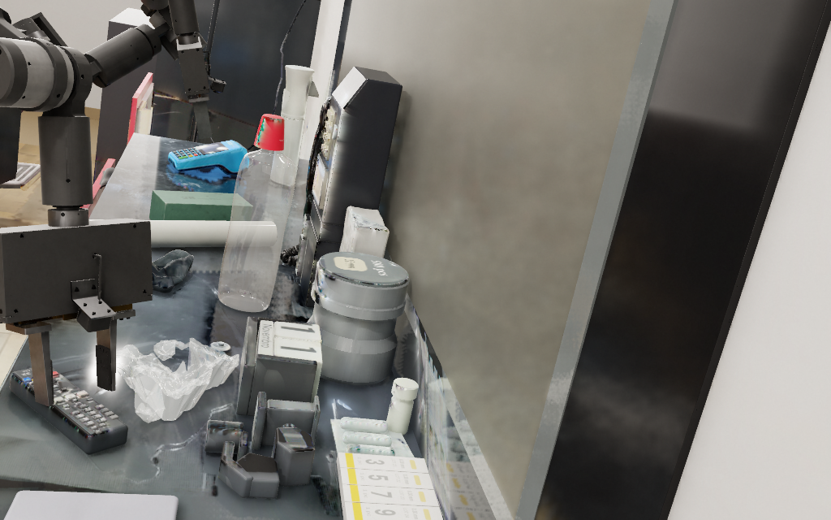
- Distance of the small white capped bottle at column 408, row 389 from the lens in millimeters?
- 1023 mm, roughly.
- Which one is deeper in the image, the black remote control or the clear bottle at column 267, row 174?
- The clear bottle, it's more distant.
- What's nearer the camera in this picture, the round jar at column 371, row 348 or the dark grey holder?
- The dark grey holder.
- Am I right that the clear bottle at column 267, row 174 is wider than 200 mm? True or false?
- False.
- From the image, estimate how long the clear bottle at column 267, row 174 really is. Report lengths in millimeters.
- I'd put the clear bottle at column 267, row 174 at 231 mm.
